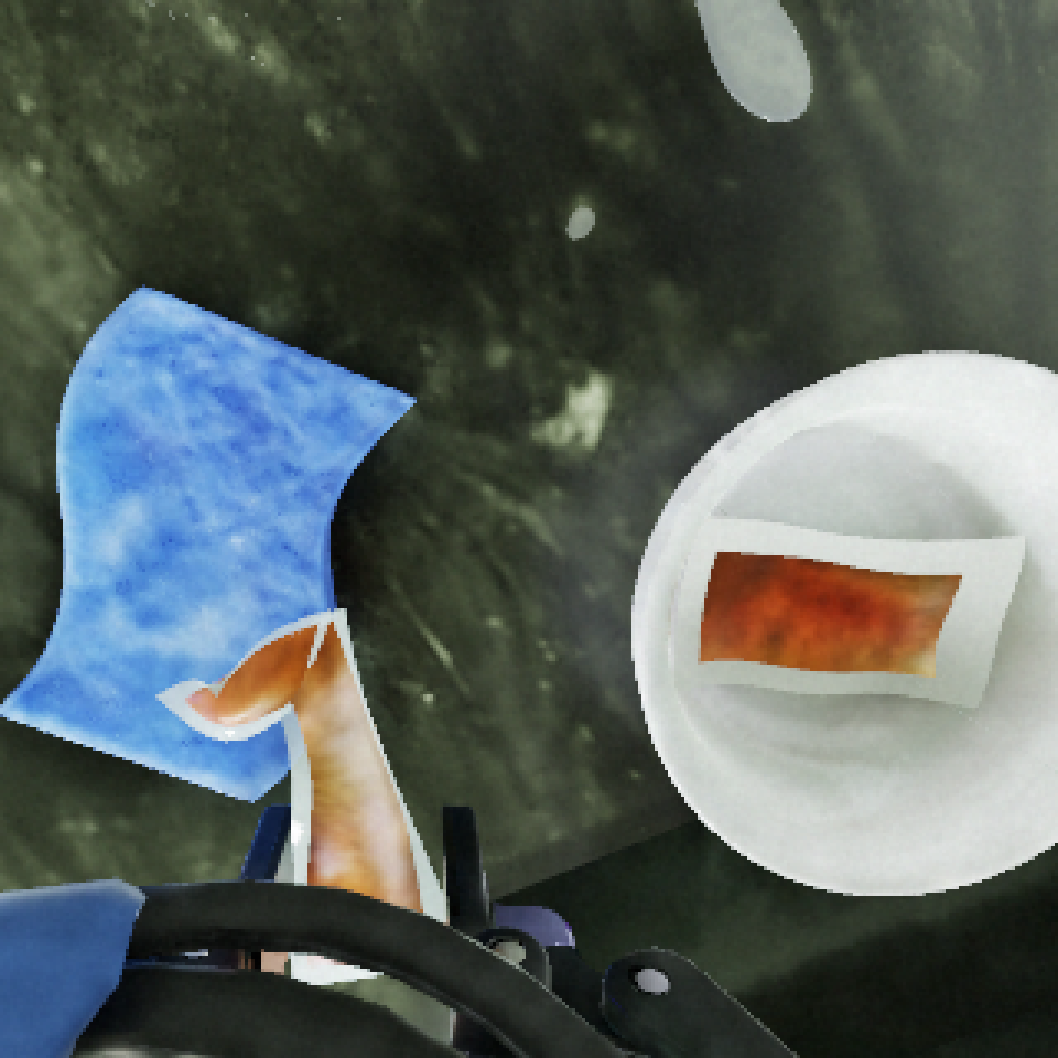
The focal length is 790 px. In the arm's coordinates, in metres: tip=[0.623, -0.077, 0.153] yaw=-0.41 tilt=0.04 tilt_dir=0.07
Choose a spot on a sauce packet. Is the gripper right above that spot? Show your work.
Sauce packet: at (738, 603)
Where the gripper would land: (377, 721)
Offset right in the image ≈ 0.094 m
Offset up in the image ≈ 0.035 m
Image right, in the arm's axes = (cos(yaw), sin(yaw)) = (cos(-0.41), sin(-0.41)) = (0.917, -0.399)
Image up, in the arm's axes = (-sin(yaw), cos(yaw)) = (0.399, 0.917)
Move = offset right · image right + offset up · image up = 0.094 · (0.917, -0.399) + 0.035 · (0.399, 0.917) = (0.100, -0.005) m
New position = tip + move = (0.623, -0.077) + (0.100, -0.005) = (0.723, -0.082) m
Length of the move = √(0.100² + (-0.005)²) = 0.100 m
Lined up (within 0.02 m)? 0.100 ≥ 0.02, so no
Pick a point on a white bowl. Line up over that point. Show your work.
White bowl: at (805, 768)
Where the gripper would land: (377, 721)
Offset right in the image ≈ 0.111 m
Offset up in the image ≈ -0.007 m
Image right, in the arm's axes = (cos(yaw), sin(yaw)) = (cos(-0.41), sin(-0.41)) = (0.917, -0.399)
Image up, in the arm's axes = (-sin(yaw), cos(yaw)) = (0.399, 0.917)
Move = offset right · image right + offset up · image up = 0.111 · (0.917, -0.399) + (-0.007) · (0.399, 0.917) = (0.099, -0.051) m
New position = tip + move = (0.623, -0.077) + (0.099, -0.051) = (0.722, -0.128) m
Length of the move = √(0.099² + (-0.051)²) = 0.111 m
Lined up before the move (within 0.02 m)? 0.111 ≥ 0.02, so no
